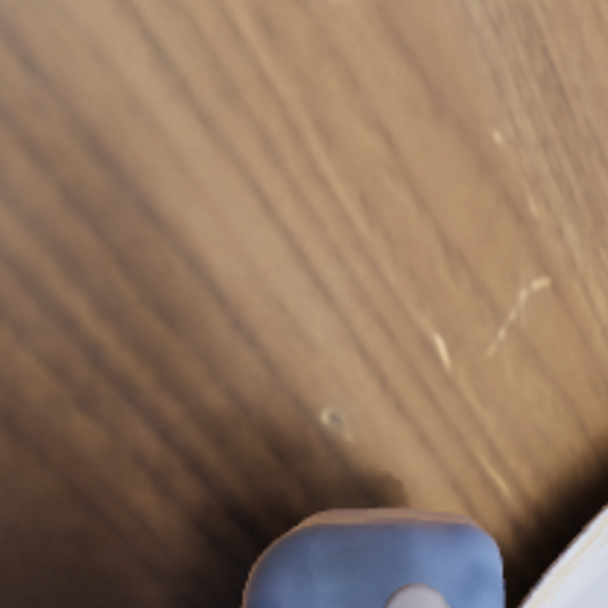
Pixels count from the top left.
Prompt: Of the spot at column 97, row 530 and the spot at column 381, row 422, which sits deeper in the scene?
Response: the spot at column 381, row 422

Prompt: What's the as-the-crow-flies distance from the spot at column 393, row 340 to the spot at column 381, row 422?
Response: approx. 0.013 meters

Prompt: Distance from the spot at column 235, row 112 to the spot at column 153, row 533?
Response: approx. 0.057 meters

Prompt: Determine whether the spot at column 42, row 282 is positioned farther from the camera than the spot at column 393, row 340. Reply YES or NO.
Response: NO

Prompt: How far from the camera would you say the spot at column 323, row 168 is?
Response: approx. 0.177 meters

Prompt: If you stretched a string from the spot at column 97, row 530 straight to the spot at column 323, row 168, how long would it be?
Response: approx. 0.058 meters

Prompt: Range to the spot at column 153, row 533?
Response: approx. 0.170 meters

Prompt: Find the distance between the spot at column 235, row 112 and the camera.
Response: approx. 0.165 meters

